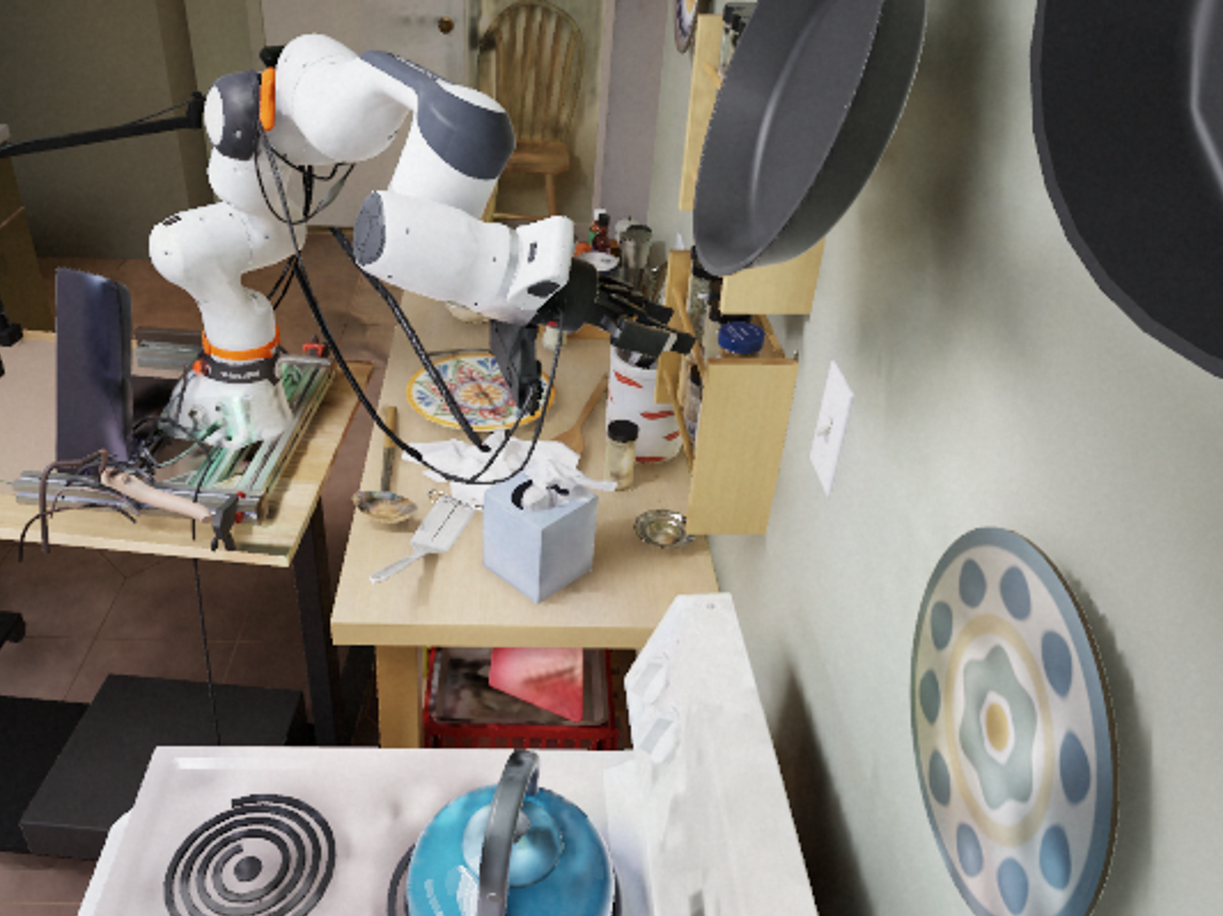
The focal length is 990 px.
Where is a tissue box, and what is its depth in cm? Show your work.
Location: (528, 522)
Opposite edges: (519, 592), (559, 461)
Size in the image = sqrt((559 - 519)^2 + (592 - 461)^2) = 137 px
Actual size ≈ 19.0 cm
Depth = focal length * actual size / size in the image = 990 * 19.0 / 137 = 137.3 cm
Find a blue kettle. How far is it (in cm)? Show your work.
Location: (561, 891)
Opposite edges: (422, 833), (598, 833)
Size in the image = 598 - 422 = 176 px
Actual size ≈ 16.9 cm
Depth = focal length * actual size / size in the image = 990 * 16.9 / 176 = 95.1 cm
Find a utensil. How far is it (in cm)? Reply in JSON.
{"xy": [391, 508], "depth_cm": 143.4}
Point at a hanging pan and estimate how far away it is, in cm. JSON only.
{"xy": [834, 120], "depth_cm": 70.4}
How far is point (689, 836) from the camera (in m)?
0.843
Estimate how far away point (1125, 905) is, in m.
0.496
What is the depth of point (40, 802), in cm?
191.8
